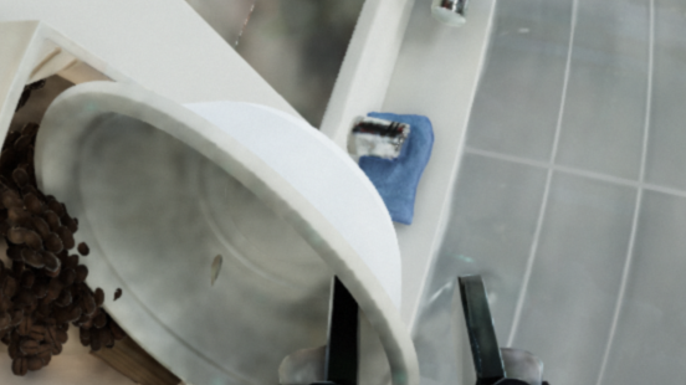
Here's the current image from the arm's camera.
TCP to the point at <326, 11> along tool axis:
424 mm
the coffee beans seen at <55, 219> horizontal offset from tool tip:
left by 123 mm
up-down alignment to the coffee beans seen at <55, 219>, tool frame:
up by 16 mm
the point at <493, 235> distance from fingertips:
366 mm
remaining gripper advance to the coffee beans seen at <55, 219>:
12 mm
